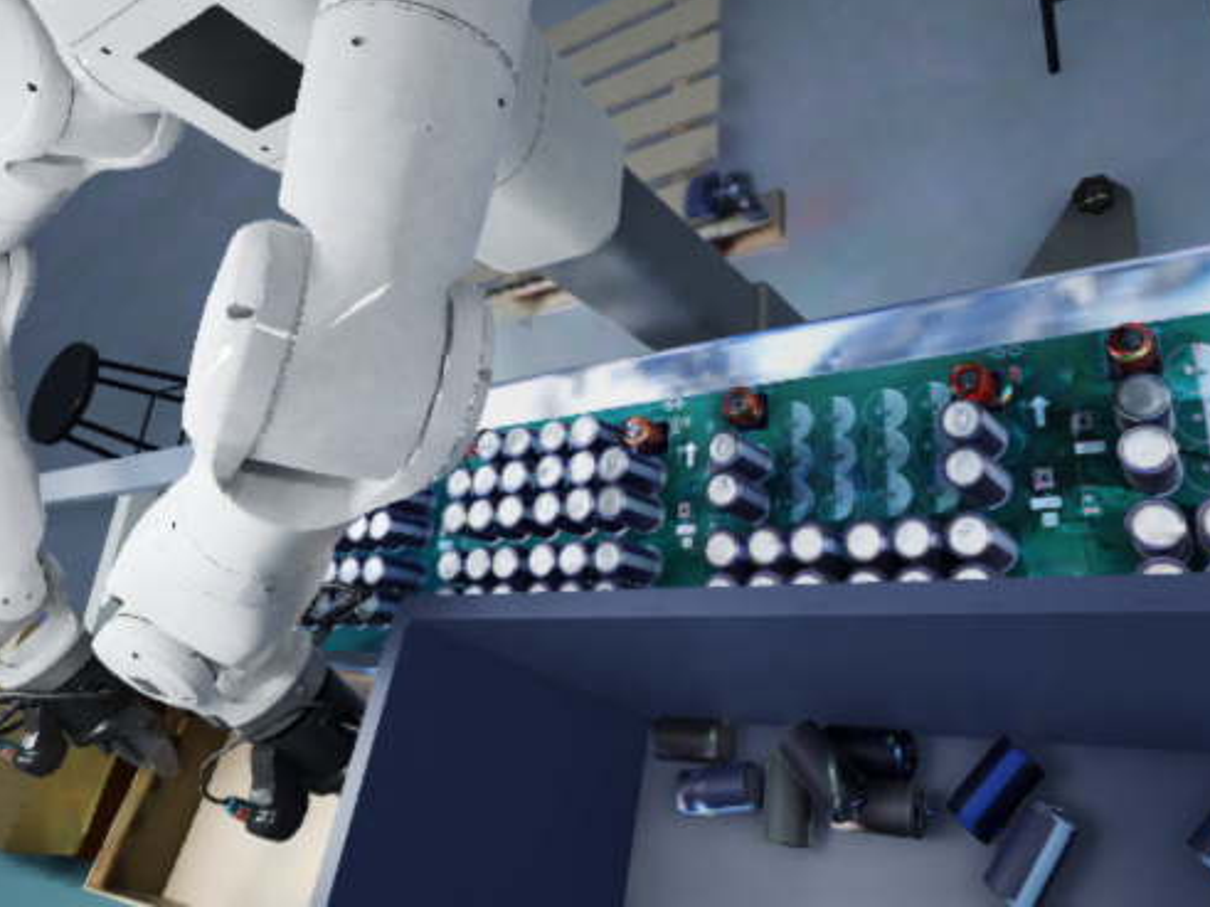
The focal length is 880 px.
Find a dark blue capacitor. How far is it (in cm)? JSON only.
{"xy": [996, 770], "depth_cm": 58.1}
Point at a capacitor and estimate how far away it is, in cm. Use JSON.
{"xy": [1159, 471], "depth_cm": 58.8}
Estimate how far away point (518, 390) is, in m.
1.035
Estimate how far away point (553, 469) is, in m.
0.883
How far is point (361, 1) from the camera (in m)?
0.370
